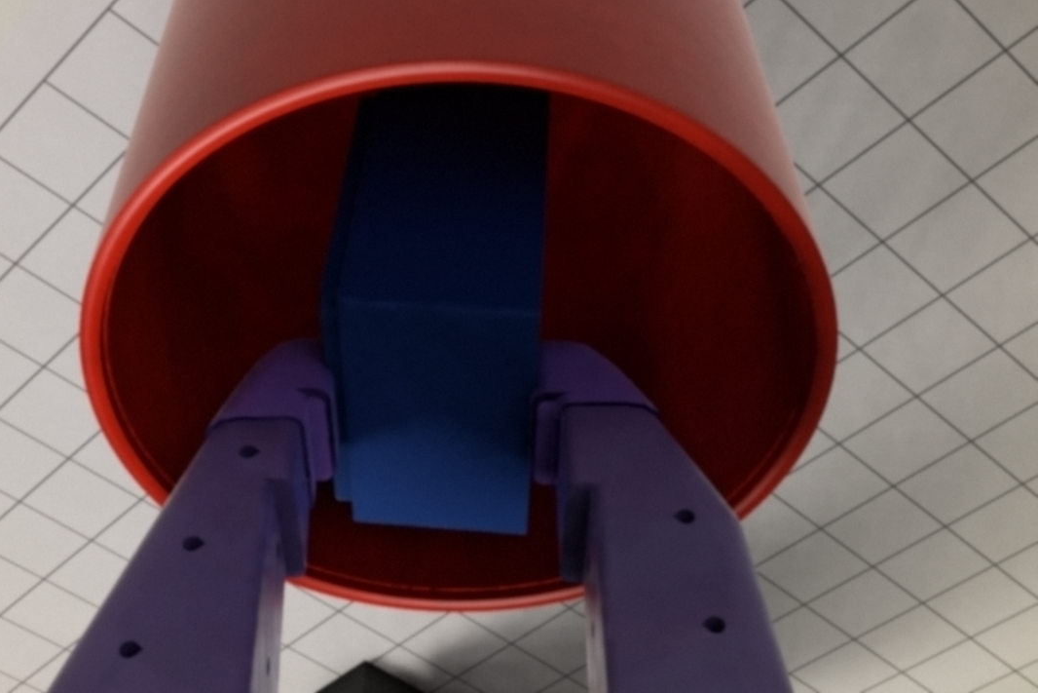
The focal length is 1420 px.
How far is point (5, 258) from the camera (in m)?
0.244
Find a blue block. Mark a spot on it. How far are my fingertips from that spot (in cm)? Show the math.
Where the fingertips would meet: pixel (478, 360), depth ~ 13.3 cm
Blue block: pixel (449, 214), depth ~ 12.6 cm
Forward = object depth - fingertip depth = 12.6 - 13.3 = -0.7 cm
Right of the fingertips ~ -0.3 cm
Down from the fingertips ~ -1.4 cm
Total distance = sqrt(forward**2 + right**2 + down**2) = sqrt((-0.7)**2 + (-0.3)**2 + (-1.4)**2) = 1.6 cm
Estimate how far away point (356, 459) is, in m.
0.133
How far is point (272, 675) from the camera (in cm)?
11.3
